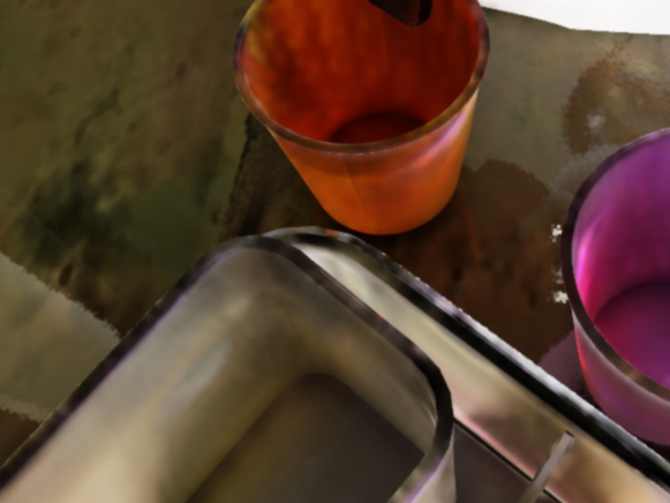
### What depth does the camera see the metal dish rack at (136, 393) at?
180 mm.

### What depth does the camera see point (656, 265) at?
288 mm.

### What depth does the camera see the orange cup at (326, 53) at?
309 mm.

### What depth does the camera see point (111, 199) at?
348 mm.

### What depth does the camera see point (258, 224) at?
333 mm.

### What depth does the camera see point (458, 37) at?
279 mm.

